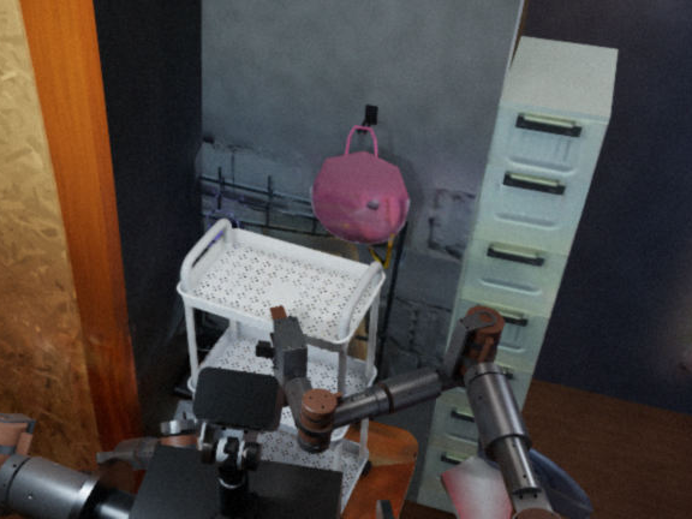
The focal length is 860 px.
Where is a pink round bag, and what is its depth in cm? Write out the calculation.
Pixel: (369, 214)
Edge pixels: (324, 163), (405, 216)
Size in pixels = √((405 − 324)² + (216 − 163)²) = 97 px
Real size ≈ 22.7 cm
Depth = focal length × real size / size in pixels = 860 × 22.7 / 97 = 201.3 cm
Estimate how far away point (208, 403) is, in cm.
112.5
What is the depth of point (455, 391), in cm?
242.5
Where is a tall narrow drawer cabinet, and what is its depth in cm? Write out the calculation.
Pixel: (522, 213)
Edge pixels: (478, 204), (575, 233)
Size in pixels = √((575 − 478)² + (233 − 204)²) = 101 px
Real size ≈ 23.0 cm
Depth = focal length × real size / size in pixels = 860 × 23.0 / 101 = 195.8 cm
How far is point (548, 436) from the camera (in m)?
2.99
